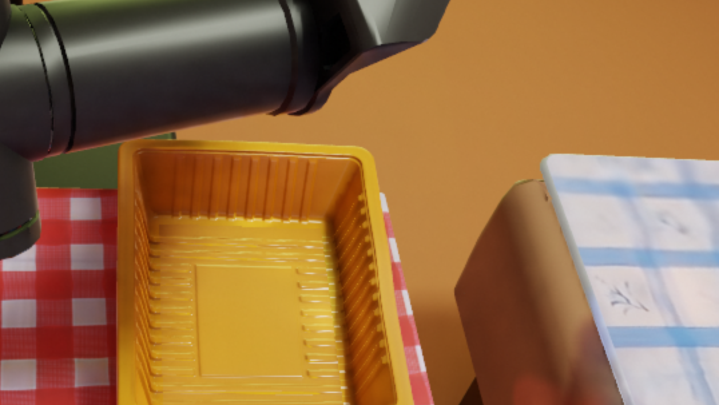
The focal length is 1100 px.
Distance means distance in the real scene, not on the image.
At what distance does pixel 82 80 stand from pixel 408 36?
16.0 centimetres

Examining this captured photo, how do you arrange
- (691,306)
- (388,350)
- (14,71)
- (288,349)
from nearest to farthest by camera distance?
(14,71)
(388,350)
(288,349)
(691,306)

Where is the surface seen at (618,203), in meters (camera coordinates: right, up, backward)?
(0.315, -0.002, -1.378)

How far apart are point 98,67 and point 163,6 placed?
4.9 centimetres

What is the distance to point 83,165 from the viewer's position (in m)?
1.44

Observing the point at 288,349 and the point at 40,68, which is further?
the point at 288,349

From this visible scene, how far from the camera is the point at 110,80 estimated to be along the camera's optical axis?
50.8 centimetres

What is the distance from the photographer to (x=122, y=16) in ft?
1.70

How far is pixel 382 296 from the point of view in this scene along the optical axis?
0.81 meters

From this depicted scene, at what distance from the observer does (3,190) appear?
1.628 feet

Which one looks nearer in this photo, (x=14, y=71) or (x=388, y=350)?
(x=14, y=71)

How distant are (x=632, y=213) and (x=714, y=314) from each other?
15.7cm

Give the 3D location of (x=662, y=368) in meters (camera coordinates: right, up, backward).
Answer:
(0.327, -0.180, -1.224)

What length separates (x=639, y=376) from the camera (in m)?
1.21

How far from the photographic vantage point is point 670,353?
1.24m

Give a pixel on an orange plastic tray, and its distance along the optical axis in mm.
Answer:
[210,296], 851 mm

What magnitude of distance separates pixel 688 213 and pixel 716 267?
0.08 meters

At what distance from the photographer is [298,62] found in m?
0.56
